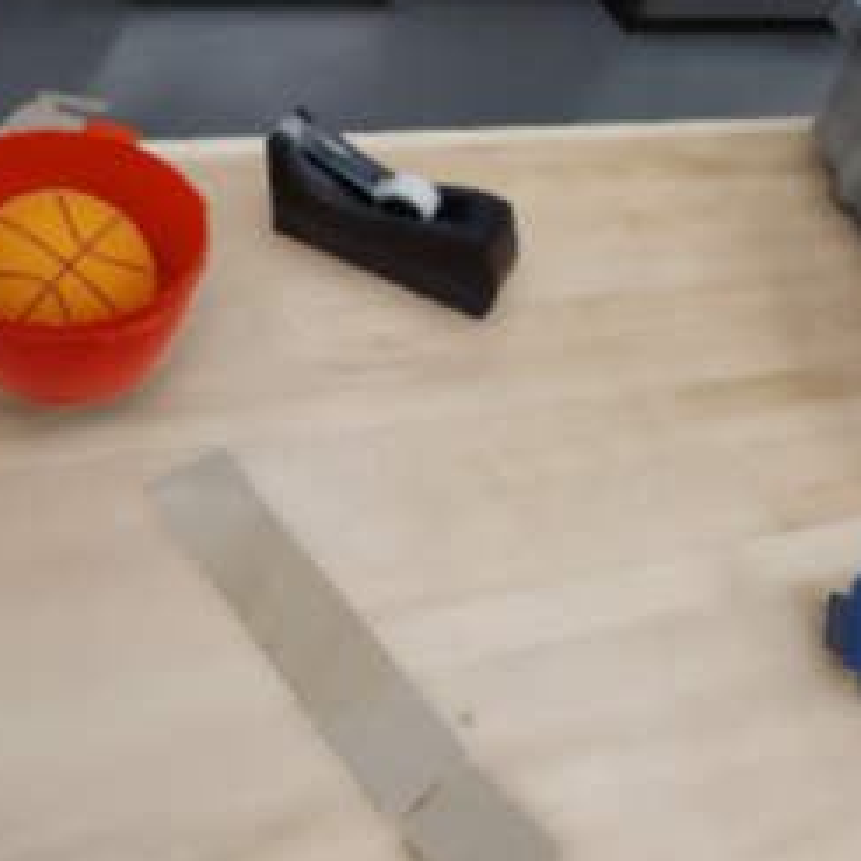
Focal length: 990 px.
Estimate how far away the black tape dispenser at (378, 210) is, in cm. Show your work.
Physical span ≈ 15.7 cm
Edge pixels: (266, 159), (514, 272)
Apparent span = sqrt((514 - 266)^2 + (272 - 159)^2) = 273 px
Depth = focal length * physical span / apparent span = 990 * 15.7 / 273 = 56.9 cm
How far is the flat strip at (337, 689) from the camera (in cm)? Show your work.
Physical span ≈ 4.2 cm
Edge pixels: (310, 713), (384, 651)
Apparent span = sqrt((384 - 310)^2 + (713 - 651)^2) = 97 px
Depth = focal length * physical span / apparent span = 990 * 4.2 / 97 = 42.9 cm
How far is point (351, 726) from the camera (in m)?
0.41
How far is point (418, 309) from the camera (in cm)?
58.6
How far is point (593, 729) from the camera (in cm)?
43.4
